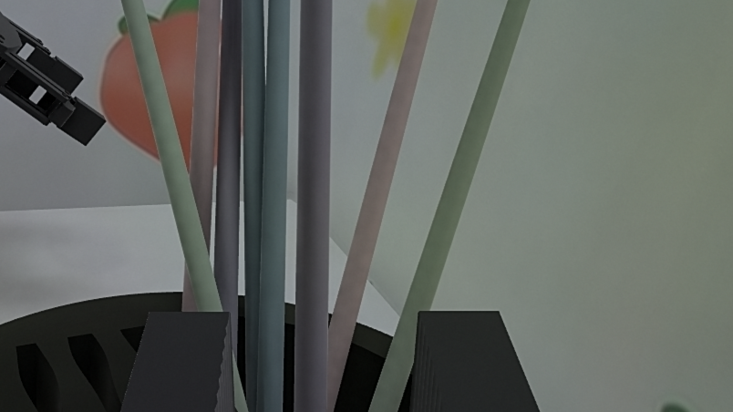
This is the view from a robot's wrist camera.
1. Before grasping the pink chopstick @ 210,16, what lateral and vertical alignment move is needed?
left by 2.0 cm, up by 1.6 cm
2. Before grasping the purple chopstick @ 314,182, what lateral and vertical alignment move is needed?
left by 0.0 cm, up by 0.8 cm
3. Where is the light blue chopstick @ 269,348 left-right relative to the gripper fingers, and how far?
left by 0.9 cm
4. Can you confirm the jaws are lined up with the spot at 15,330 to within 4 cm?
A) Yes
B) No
B
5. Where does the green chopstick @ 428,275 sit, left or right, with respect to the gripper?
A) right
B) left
A
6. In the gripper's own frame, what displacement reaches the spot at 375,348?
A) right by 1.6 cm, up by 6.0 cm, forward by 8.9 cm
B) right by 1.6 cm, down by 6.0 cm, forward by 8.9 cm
B
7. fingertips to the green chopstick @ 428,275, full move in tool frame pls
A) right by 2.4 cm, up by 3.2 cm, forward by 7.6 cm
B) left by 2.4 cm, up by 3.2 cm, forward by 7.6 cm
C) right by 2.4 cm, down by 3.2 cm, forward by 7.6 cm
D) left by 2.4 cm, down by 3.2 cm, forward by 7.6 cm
C
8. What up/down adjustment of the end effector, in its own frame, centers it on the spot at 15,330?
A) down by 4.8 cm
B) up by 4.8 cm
A
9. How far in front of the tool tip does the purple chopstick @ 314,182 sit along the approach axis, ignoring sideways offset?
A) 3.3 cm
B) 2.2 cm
A
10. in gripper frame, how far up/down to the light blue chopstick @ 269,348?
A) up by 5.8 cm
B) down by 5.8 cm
B
